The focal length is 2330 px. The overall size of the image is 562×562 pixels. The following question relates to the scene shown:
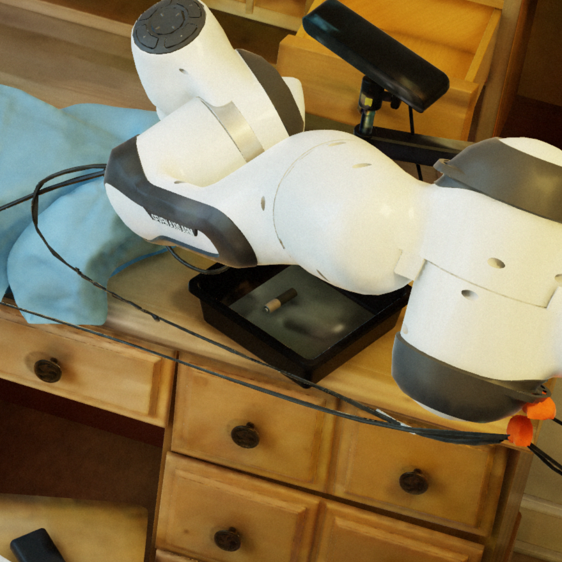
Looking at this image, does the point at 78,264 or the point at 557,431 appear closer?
the point at 78,264

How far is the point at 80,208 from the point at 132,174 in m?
0.367

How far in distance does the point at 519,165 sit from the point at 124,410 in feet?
2.990

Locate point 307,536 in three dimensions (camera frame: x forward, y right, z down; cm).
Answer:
(255.5, 2.9, 28.0)

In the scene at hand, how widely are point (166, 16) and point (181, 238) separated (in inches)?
8.49

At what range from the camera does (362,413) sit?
241.4cm

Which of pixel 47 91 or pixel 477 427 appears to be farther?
pixel 47 91

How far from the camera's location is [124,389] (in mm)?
2480

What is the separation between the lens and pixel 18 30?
9.066 feet

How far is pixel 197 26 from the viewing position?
2032 millimetres

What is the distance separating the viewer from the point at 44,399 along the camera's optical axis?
130.06 inches

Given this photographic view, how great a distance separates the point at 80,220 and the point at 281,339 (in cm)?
24.1

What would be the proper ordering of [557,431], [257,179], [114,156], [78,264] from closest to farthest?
[257,179]
[114,156]
[78,264]
[557,431]

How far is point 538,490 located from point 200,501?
80.8 centimetres

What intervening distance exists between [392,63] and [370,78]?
3.5cm

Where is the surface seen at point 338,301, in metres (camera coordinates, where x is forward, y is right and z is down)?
(2.460, 0.061, 0.022)

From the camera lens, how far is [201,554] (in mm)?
2614

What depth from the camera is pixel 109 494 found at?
10.794 feet

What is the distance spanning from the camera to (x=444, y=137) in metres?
2.414

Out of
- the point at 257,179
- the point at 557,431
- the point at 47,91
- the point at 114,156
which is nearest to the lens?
the point at 257,179

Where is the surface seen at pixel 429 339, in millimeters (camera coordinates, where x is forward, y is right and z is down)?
(1718, 109, 43)

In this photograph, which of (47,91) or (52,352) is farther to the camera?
(47,91)

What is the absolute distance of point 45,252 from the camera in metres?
2.367
